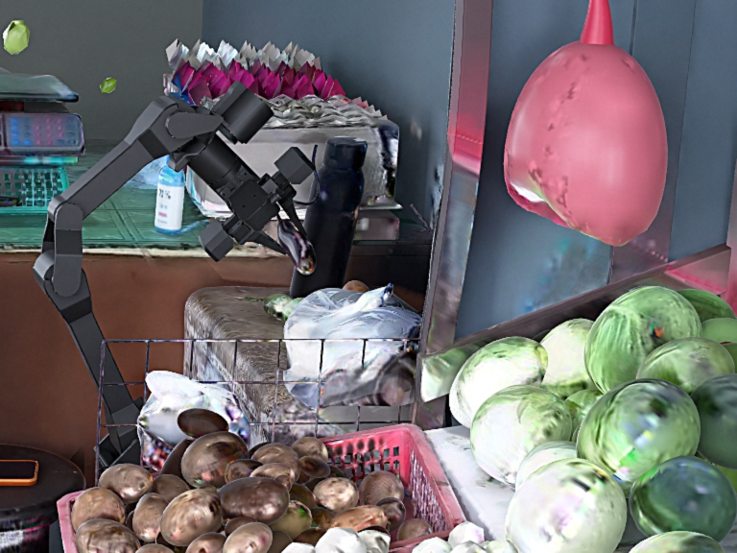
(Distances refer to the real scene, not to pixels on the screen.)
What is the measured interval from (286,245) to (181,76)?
3.013ft

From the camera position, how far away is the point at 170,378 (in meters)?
2.079

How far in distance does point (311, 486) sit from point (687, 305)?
0.498 meters

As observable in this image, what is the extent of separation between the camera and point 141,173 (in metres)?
3.204

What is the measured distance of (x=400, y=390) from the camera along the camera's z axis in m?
2.167

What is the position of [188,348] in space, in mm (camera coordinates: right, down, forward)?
(-281, 112, 2643)

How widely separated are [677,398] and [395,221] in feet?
3.643

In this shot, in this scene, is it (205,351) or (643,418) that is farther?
(205,351)

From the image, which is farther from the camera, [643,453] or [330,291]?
[330,291]

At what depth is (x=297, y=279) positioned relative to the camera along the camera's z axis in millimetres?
2674

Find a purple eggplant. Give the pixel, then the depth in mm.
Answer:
[290, 236], 2330 mm

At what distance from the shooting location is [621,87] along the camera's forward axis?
194.8 cm

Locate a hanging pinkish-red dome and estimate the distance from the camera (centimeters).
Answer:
(562, 112), 195.3 centimeters

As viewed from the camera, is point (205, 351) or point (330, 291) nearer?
point (330, 291)

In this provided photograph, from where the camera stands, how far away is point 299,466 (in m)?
2.023

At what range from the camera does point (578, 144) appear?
1941 mm

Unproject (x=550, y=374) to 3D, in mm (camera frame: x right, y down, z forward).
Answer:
(222, 120, 2059)

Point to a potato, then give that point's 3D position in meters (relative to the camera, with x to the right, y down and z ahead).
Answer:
(178, 515), at (-0.208, 0.262, 1.858)

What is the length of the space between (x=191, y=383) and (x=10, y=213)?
878mm

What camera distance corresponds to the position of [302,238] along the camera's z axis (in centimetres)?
231.4
